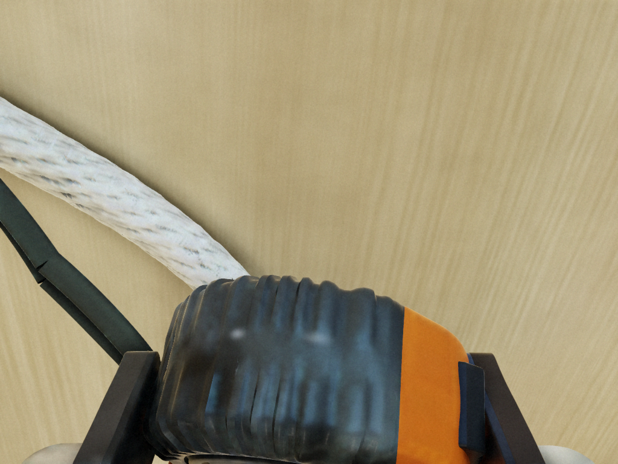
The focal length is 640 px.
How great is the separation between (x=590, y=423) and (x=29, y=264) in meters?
0.298

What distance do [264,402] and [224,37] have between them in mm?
116

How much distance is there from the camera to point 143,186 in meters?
0.204

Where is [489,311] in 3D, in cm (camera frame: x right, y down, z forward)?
(7.7, 3.4, 27.3)

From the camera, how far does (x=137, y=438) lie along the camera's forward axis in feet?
0.419

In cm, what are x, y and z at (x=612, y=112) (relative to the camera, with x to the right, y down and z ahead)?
(10.5, -4.1, 21.9)

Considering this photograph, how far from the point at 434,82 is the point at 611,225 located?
4.06 inches

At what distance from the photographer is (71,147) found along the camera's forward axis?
189 millimetres

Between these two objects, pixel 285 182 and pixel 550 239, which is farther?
pixel 550 239

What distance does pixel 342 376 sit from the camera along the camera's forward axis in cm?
11.3

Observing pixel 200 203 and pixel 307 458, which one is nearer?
pixel 307 458

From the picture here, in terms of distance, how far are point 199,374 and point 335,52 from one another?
0.373ft

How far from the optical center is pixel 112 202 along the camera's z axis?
0.195 meters

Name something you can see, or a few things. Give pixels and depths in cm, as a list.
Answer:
- white rope [102, 180]: 19.3 cm

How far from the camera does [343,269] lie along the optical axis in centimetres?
24.7

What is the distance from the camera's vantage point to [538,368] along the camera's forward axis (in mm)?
302

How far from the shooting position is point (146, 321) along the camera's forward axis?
0.250 meters

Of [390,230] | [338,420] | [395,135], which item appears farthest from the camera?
[390,230]
